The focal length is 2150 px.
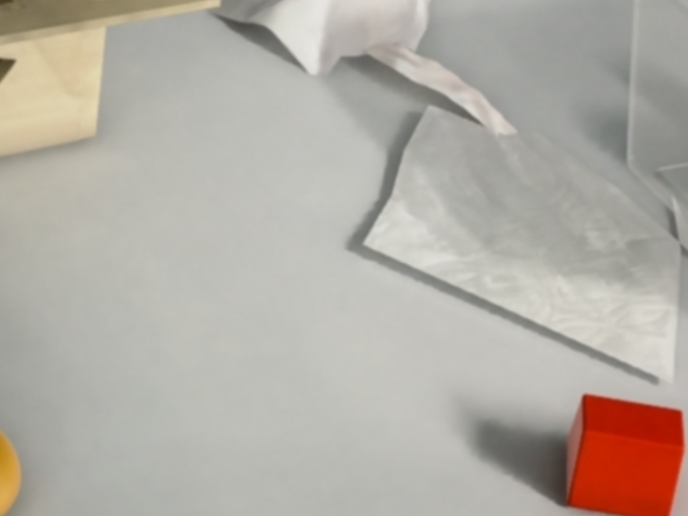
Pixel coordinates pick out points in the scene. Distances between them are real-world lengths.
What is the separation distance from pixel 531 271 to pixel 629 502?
0.155 meters

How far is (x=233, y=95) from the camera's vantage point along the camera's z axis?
3.418 ft

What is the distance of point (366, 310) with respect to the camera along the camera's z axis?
0.915 m

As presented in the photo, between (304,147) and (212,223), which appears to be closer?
(212,223)

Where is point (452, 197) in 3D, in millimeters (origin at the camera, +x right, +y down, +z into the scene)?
(50, -28, 990)

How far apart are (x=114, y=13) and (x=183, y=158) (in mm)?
165

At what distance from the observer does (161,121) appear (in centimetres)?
101.3

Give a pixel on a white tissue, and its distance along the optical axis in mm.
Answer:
[574, 233], 982 mm

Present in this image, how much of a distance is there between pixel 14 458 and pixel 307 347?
14.8 cm

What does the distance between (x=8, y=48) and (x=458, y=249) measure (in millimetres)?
217

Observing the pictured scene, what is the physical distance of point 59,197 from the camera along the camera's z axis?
37.41 inches

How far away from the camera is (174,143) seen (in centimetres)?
99.9

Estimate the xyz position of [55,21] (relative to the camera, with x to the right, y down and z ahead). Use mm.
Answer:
(-110, -91, 821)

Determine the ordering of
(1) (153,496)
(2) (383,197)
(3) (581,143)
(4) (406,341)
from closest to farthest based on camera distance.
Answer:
(1) (153,496) < (4) (406,341) < (2) (383,197) < (3) (581,143)

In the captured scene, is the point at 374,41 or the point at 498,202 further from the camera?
the point at 374,41

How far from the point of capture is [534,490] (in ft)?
2.742

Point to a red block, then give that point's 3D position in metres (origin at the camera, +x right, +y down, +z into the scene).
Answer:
(617, 436), at (0.104, 0.068, 0.818)

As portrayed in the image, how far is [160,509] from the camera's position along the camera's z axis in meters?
0.796

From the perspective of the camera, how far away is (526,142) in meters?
1.040
